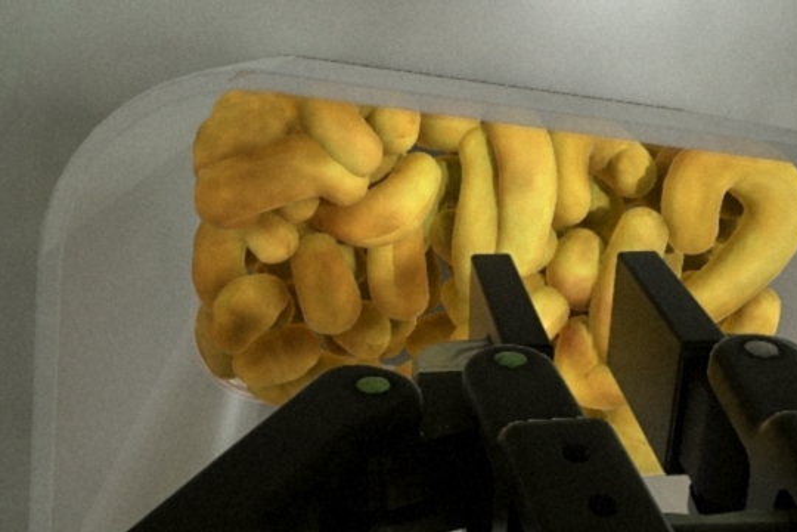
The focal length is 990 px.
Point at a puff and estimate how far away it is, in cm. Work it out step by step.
Position in the image: (241, 311)
Edges: (211, 343), (277, 277)
Apparent size = √((277 - 211)² + (343 - 277)²) = 93 px
Real size ≈ 2.3 cm
Depth = focal length × real size / apparent size = 990 × 2.3 / 93 = 24.5 cm
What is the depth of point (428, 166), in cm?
23.1
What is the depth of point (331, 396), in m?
0.120
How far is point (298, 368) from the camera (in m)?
0.251
